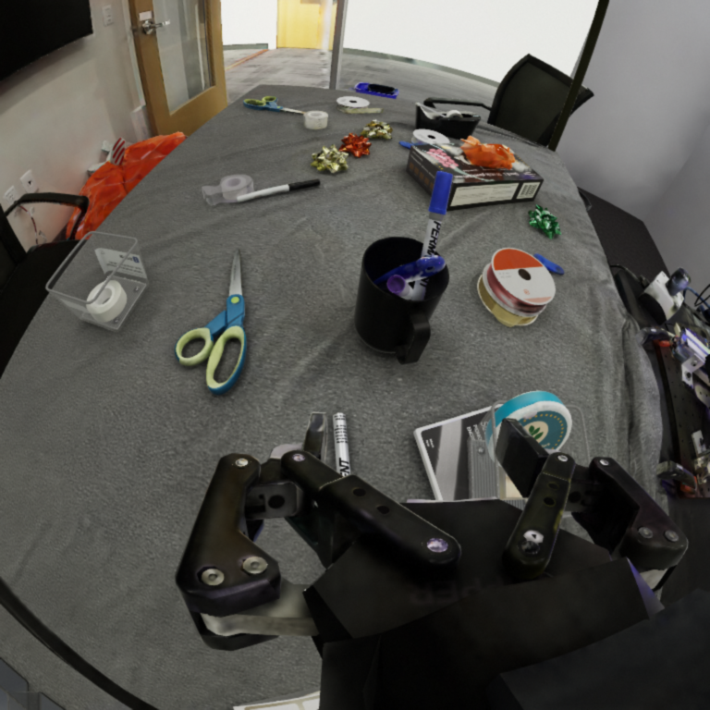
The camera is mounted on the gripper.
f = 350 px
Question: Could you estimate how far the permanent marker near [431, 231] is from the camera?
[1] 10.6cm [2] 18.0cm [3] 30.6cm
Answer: 3

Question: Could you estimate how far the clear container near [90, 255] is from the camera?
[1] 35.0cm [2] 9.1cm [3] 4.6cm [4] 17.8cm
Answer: 1

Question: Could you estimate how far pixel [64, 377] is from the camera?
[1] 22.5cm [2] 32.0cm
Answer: 2

